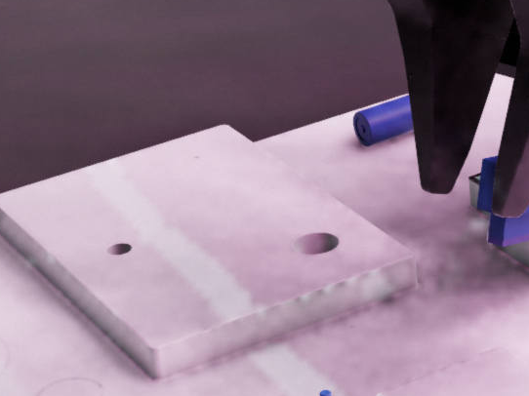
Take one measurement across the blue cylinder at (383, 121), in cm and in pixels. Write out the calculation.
True size ~ 1.5 cm
Edge pixels: (378, 104), (390, 139)
Size in pixels = sqrt((390 - 378)**2 + (139 - 104)**2) = 37 px
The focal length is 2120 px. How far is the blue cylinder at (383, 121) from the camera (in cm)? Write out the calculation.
Distance from the camera = focal length * true size / size in pixels = 2120 * 1.5 / 37 = 85.9 cm
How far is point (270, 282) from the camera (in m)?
0.750
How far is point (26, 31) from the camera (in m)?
1.051
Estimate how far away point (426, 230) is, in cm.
80.6
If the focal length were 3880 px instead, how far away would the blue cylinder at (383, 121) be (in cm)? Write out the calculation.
Distance from the camera = focal length * true size / size in pixels = 3880 * 1.5 / 37 = 157.3 cm
